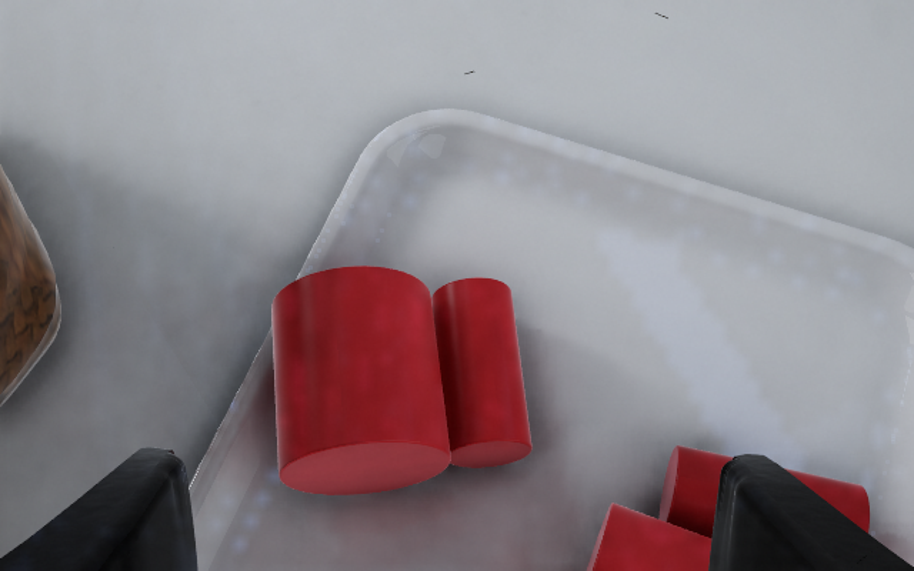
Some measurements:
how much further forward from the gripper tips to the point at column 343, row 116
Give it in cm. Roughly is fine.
Approx. 24 centimeters.
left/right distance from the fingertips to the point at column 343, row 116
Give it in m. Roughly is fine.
Left 0.04 meters.
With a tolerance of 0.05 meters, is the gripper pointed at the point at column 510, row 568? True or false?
False.
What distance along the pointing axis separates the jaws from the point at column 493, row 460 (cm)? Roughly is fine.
Approx. 14 centimeters.
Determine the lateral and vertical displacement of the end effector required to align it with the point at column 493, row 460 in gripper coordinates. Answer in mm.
Right 12 millimeters and down 77 millimeters.
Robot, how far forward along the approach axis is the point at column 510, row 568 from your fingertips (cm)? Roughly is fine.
Approx. 12 centimeters.
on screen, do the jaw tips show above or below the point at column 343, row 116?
Below.
